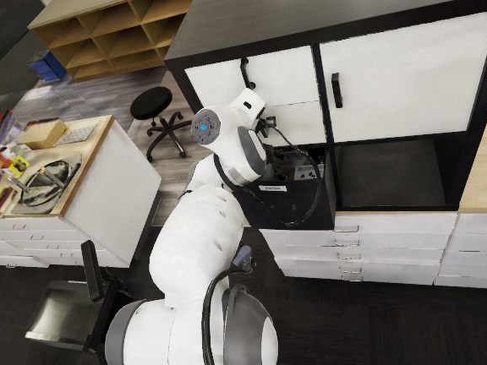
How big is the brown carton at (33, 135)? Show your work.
Actual size ≈ 33.0 cm
Edge pixels: (16, 138), (65, 131)
Size in the image = √((65 − 16)² + (138 − 131)²) = 49 px
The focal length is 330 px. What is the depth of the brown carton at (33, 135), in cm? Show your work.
Distance = focal length × actual size ÷ size in the image = 330 × 33.0 ÷ 49 = 222.2 cm
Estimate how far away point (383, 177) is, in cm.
126.8
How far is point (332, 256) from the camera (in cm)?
164.8
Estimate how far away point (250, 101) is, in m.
0.757
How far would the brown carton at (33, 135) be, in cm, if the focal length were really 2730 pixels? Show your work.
Distance = focal length × actual size ÷ size in the image = 2730 × 33.0 ÷ 49 = 1838.6 cm
